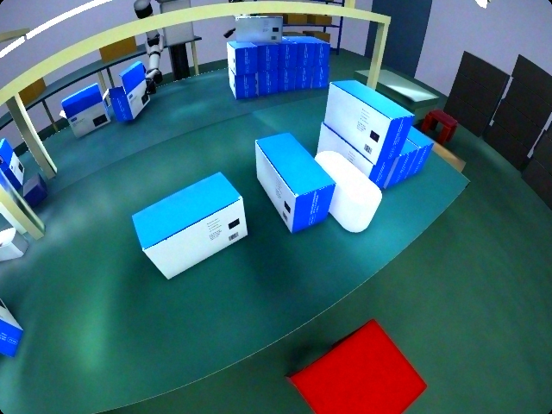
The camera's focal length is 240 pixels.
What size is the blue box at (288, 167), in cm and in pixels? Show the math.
Real size ≈ 20.9 cm
Opposite edges: (269, 136), (321, 221)
Apparent size = √((321 − 269)² + (221 − 136)²) = 100 px
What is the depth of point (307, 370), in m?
0.52
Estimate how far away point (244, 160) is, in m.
0.61
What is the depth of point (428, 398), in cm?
71.3
